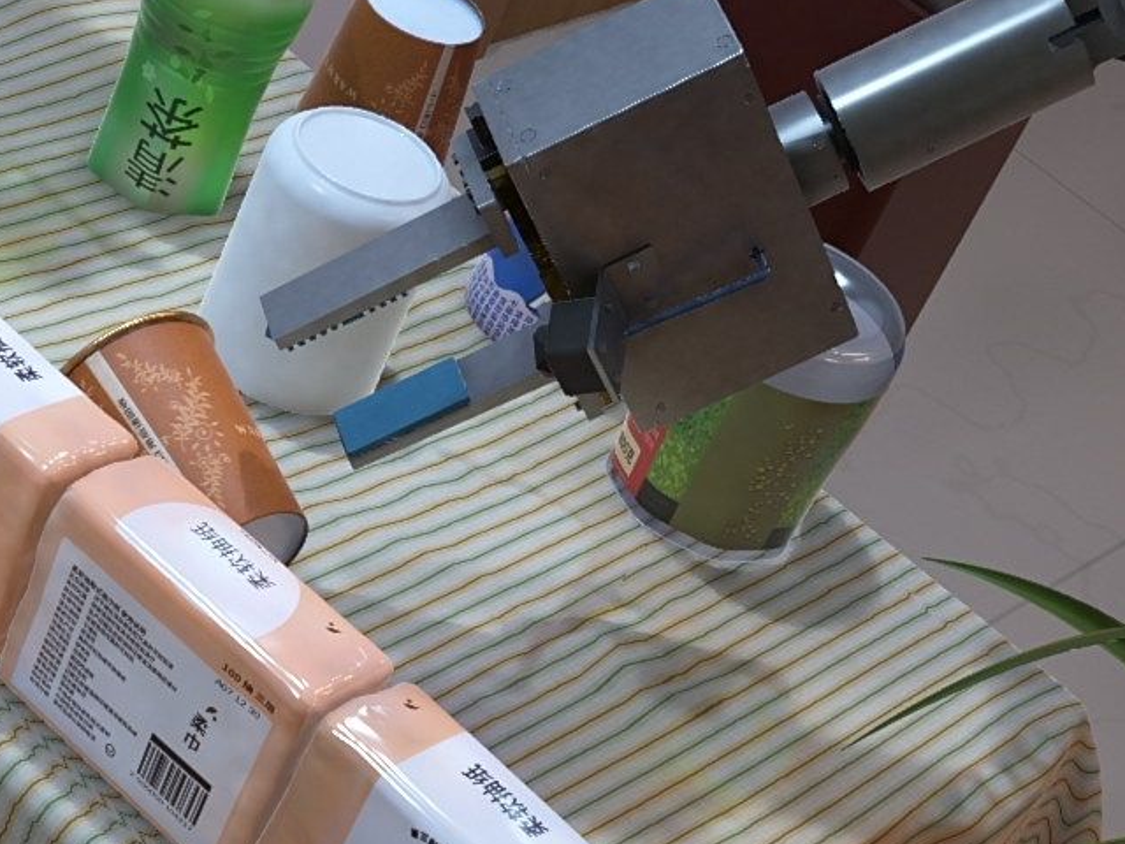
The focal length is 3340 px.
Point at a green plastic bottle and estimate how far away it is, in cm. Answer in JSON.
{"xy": [229, 13], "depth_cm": 128.2}
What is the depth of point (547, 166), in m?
1.064
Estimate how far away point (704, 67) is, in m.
1.051
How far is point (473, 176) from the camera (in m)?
1.085
